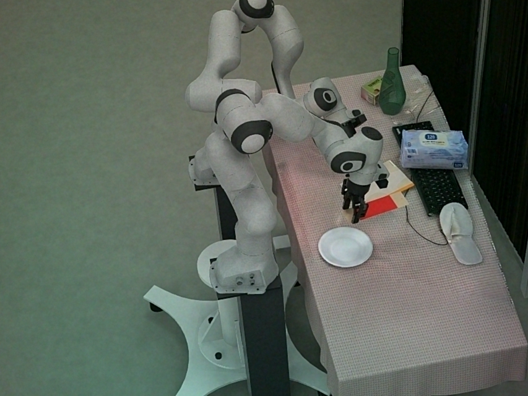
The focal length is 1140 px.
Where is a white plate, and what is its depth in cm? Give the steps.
Location: (346, 250)
Edges: (318, 247), (372, 247)
Apparent span = 372 − 318 = 54 px
Actual span ≈ 17.7 cm
Distance from the camera = focal length × actual span / apparent span = 1140 × 17.7 / 54 = 373.7 cm
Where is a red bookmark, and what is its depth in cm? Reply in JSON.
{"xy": [393, 204], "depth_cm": 368.2}
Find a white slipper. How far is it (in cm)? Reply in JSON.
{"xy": [457, 219], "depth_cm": 376.7}
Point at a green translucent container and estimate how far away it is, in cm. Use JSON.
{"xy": [390, 94], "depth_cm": 409.7}
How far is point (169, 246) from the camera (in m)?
4.782
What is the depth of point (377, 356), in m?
3.428
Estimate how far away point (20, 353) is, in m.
4.441
